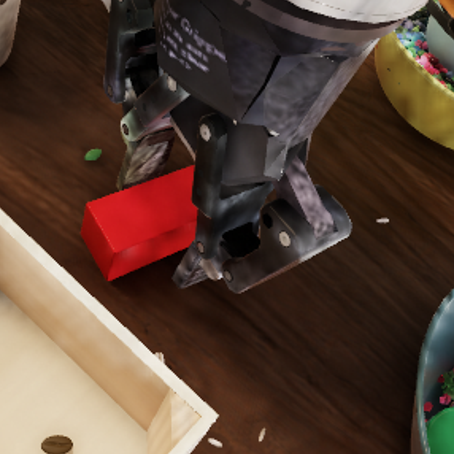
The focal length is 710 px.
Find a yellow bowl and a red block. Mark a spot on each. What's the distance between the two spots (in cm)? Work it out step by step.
Yellow bowl: at (435, 107), depth ≈ 41.8 cm
Red block: at (130, 215), depth ≈ 33.1 cm
Difference across the image ≈ 17.0 cm
Depth difference = 41.8 - 33.1 = 8.7 cm
Straight-line distance = √(difference across the image² + depth difference²) = √(17.0² + 8.7²) = 19.1 cm
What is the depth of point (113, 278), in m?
0.340
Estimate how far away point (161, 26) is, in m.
0.232
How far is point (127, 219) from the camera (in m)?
0.329
